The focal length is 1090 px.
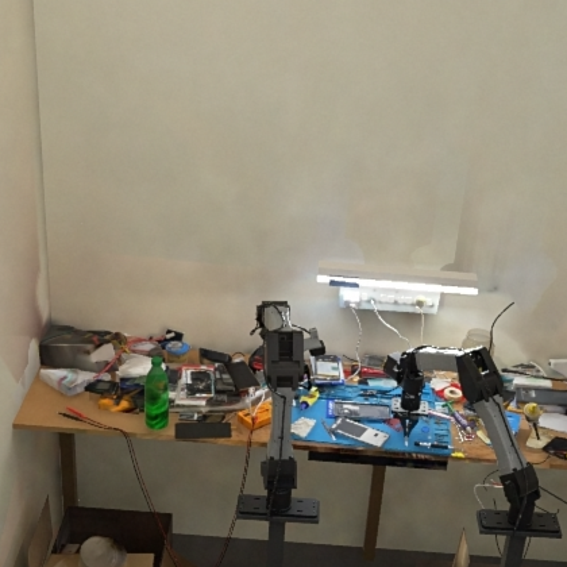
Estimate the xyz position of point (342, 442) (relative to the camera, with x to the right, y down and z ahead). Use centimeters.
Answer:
(16.4, 44.3, 302.2)

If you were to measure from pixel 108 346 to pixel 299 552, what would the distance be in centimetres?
108.2

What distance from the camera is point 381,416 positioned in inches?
123.43

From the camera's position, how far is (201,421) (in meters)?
3.07

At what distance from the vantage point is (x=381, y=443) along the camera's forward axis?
301.2 cm

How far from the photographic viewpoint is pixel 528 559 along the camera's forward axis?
12.258ft

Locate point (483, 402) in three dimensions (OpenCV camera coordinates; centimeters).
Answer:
(50.3, 30.0, 271.1)

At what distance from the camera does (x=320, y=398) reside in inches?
126.41

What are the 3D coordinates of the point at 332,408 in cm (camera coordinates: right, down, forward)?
(14.4, 36.5, 316.3)

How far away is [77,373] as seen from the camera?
3200 mm

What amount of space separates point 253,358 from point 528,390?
841 mm

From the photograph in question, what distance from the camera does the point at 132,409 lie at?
3090mm

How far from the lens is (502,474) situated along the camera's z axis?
270.9 centimetres

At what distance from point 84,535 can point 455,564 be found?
1220 millimetres

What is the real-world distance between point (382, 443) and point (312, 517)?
0.38m

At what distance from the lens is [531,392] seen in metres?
3.25
